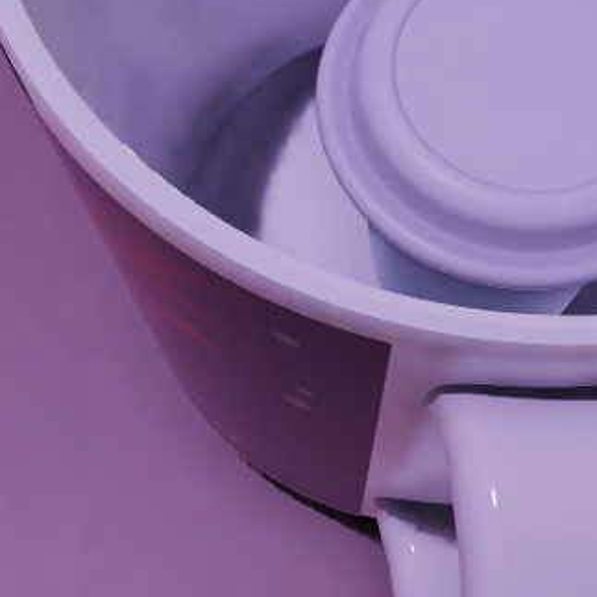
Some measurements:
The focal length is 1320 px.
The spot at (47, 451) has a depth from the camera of 153 mm.
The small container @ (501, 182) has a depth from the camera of 115 mm.
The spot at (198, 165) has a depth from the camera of 160 mm.
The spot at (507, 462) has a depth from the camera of 81 mm.
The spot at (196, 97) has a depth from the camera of 156 mm.
